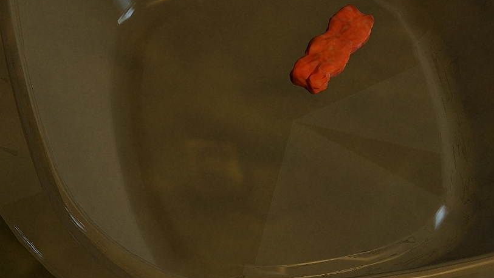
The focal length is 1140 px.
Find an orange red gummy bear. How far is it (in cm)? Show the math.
Position in the image: (307, 70)
Edges: (300, 86), (361, 13)
Size in the image = sqrt((361 - 300)^2 + (86 - 13)^2) = 95 px
Physical size: about 2.9 cm
Depth = focal length * physical size / size in the image = 1140 * 2.9 / 95 = 34.8 cm
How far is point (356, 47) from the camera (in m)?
0.336
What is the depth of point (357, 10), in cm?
33.7
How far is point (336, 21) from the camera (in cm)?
33.4
